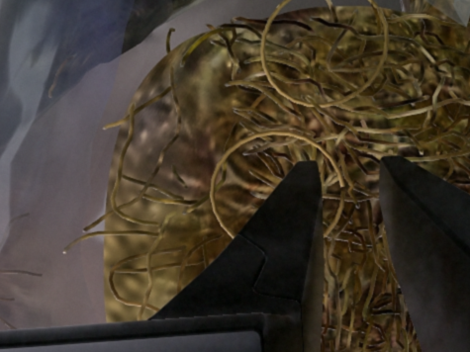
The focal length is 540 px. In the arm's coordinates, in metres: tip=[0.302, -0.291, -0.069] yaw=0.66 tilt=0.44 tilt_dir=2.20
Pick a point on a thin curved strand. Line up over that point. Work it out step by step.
Thin curved strand: pixel (326, 153)
Where the gripper would land: (340, 177)
Offset right in the picture ≈ -0.003 m
Offset up in the picture ≈ 0.006 m
Picture right, in the arm's axes = (cos(yaw), sin(yaw)) = (cos(0.66), sin(0.66)) = (0.790, 0.613)
Picture up, in the arm's axes = (-sin(yaw), cos(yaw)) = (-0.613, 0.790)
Move = offset right × picture right + offset up × picture up = -0.003 × (0.790, 0.613) + 0.006 × (-0.613, 0.790) = (-0.006, 0.003) m
New position = tip + move = (0.302, -0.291) + (-0.006, 0.003) = (0.296, -0.288) m
Length of the move = √((-0.006)² + 0.003²) = 0.007 m
Lined up already (within 0.02 m)? 0.007 < 0.02, so yes
